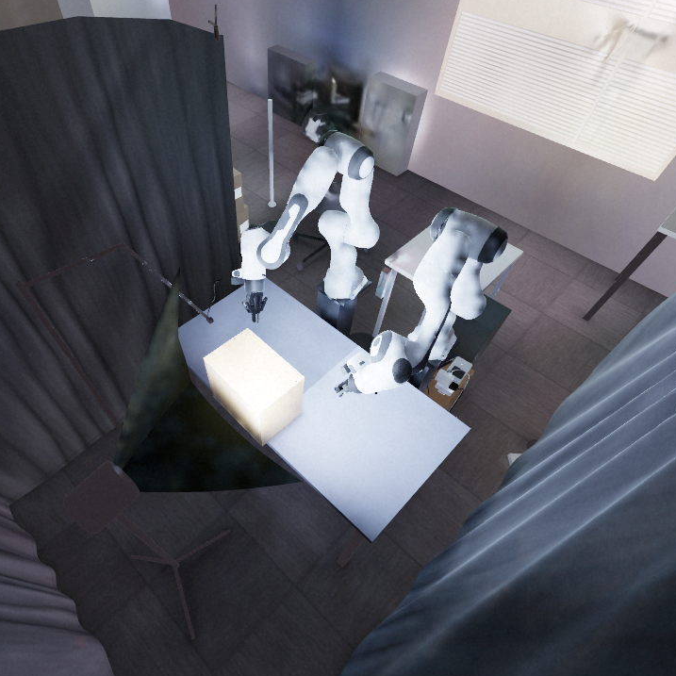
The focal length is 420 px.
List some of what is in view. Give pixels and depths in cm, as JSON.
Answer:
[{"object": "light wooden box", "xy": [262, 373], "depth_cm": 139.1}]

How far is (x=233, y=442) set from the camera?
1383 millimetres

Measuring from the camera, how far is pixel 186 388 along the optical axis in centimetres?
150.1

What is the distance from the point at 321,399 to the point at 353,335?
969 mm

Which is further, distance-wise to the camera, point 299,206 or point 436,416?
point 436,416

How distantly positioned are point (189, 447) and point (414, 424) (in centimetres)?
85.7

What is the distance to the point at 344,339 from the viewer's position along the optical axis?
1.866m

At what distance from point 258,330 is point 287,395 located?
0.549 metres

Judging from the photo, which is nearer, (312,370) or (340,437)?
(340,437)

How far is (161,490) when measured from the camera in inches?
41.06

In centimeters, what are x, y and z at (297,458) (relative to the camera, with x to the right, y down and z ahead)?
(-14.5, 44.1, 148.3)

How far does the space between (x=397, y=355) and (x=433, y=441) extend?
0.544 meters

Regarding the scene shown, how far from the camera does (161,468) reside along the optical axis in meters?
1.123

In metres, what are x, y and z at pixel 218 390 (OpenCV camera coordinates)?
(-0.444, 0.194, 1.501)

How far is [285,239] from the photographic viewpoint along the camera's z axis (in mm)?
1433

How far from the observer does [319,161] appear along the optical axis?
1.419m

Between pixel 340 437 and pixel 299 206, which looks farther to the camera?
pixel 340 437

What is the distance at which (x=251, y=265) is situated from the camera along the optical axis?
5.015 ft
